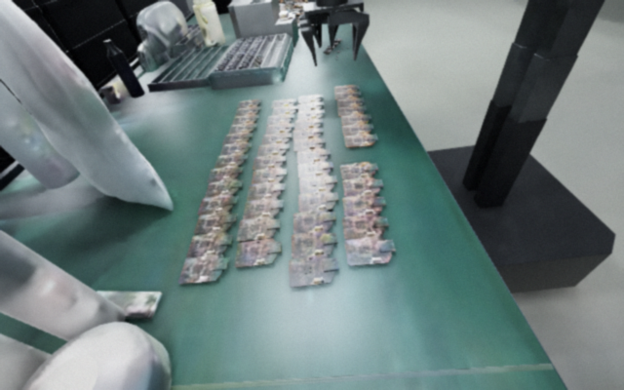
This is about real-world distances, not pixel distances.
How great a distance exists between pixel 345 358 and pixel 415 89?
2.390m

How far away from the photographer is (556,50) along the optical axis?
0.648 meters

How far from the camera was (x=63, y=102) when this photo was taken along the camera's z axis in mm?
325

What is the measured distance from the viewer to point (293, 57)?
93.0 centimetres

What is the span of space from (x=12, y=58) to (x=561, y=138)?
87.43 inches

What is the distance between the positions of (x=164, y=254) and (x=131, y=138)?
1.308 feet

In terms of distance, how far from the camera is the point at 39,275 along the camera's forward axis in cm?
24.0

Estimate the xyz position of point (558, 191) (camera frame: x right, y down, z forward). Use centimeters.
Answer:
(90.9, -1.3, 102.9)

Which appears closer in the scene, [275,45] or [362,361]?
[362,361]

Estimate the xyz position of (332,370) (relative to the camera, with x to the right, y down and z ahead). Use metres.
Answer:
(0.020, 0.170, 0.269)

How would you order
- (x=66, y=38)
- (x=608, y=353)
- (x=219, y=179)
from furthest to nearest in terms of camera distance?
1. (x=608, y=353)
2. (x=66, y=38)
3. (x=219, y=179)

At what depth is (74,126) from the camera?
1.144 feet

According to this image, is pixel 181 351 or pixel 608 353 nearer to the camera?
pixel 181 351

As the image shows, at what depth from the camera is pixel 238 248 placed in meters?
0.382

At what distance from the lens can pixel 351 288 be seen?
327 mm

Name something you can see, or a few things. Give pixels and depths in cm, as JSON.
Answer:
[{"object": "circuit board", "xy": [268, 137], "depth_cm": 57.6}, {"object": "white plastic bag", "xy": [66, 111], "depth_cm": 33.0}]

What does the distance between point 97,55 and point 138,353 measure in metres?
1.042

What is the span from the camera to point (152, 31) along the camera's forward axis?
0.947 metres
